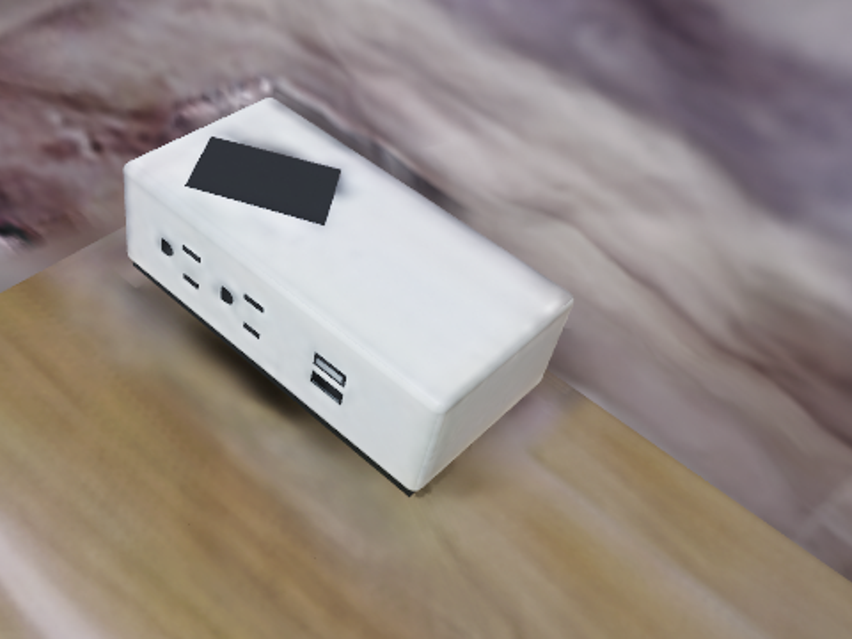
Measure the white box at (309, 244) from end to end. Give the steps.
True size ≈ 14.4 cm
Edge pixels: (181, 136), (507, 410)
Size in the image = sqrt((507 - 181)^2 + (410 - 136)^2) = 426 px
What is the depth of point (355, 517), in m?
0.287
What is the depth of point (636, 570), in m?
0.285
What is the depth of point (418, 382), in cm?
26.4
